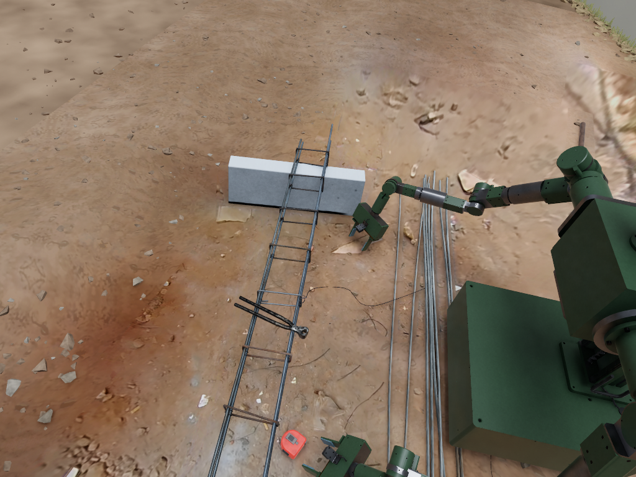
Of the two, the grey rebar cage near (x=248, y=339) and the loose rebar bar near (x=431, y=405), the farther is the loose rebar bar.
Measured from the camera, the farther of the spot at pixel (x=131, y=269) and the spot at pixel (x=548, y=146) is the spot at pixel (x=548, y=146).
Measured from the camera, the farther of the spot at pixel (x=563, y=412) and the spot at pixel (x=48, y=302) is the spot at pixel (x=48, y=302).
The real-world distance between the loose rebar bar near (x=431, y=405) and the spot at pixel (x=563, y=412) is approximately 39 cm.
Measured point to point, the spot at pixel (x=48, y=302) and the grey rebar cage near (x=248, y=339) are 81 cm apart.
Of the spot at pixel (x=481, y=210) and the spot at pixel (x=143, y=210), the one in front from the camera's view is the spot at pixel (x=481, y=210).
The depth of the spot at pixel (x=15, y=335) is 145 cm.
